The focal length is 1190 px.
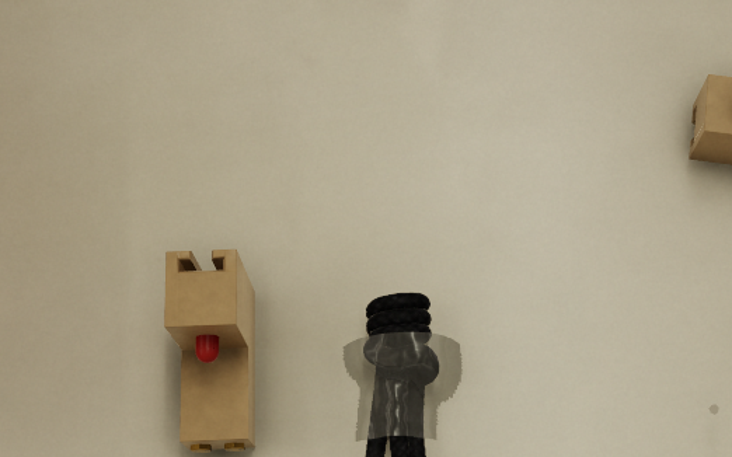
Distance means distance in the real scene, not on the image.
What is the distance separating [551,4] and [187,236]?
0.176 meters

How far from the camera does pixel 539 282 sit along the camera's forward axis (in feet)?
1.478

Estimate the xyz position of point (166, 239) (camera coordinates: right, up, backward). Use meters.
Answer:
(-0.077, -0.004, -0.463)

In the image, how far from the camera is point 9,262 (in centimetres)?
46.2

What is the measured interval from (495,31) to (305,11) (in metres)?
0.079

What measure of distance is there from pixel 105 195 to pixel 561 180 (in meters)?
0.178

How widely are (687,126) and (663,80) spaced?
22mm

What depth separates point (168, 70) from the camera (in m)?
0.488

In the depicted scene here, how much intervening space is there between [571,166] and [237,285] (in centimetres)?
14.5

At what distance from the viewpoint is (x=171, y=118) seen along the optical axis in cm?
48.0

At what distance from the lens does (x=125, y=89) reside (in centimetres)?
48.6

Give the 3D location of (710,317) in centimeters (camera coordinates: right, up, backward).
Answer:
(13.0, -3.4, -44.3)

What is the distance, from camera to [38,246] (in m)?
0.464

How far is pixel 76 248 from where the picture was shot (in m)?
0.463

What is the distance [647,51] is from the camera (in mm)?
483

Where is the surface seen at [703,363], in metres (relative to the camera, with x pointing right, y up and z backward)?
(0.126, -0.051, -0.437)

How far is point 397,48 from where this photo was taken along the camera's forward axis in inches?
19.19

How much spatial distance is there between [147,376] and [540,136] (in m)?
0.178
